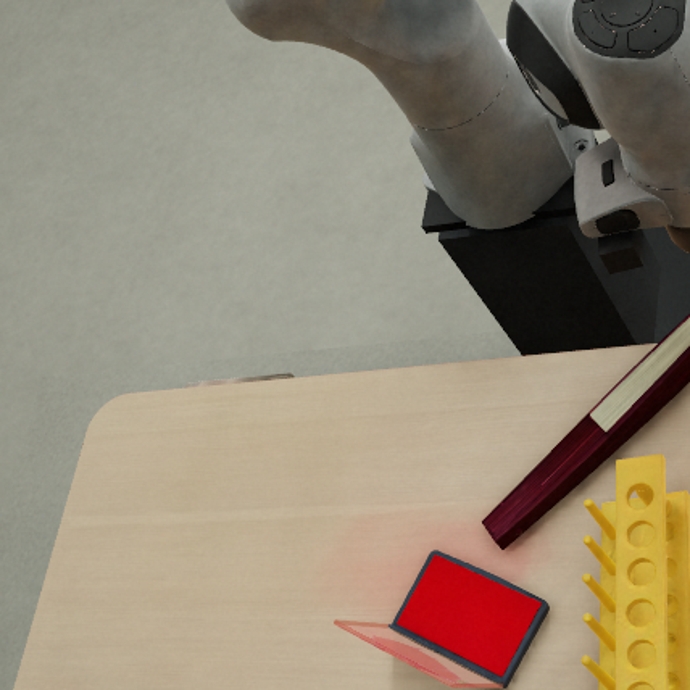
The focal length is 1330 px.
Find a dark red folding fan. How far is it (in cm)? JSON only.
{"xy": [584, 437], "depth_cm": 115.7}
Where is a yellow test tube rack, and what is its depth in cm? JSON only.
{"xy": [653, 590], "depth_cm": 98.7}
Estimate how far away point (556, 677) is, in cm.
108.4
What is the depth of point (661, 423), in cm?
115.4
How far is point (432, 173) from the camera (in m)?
1.33
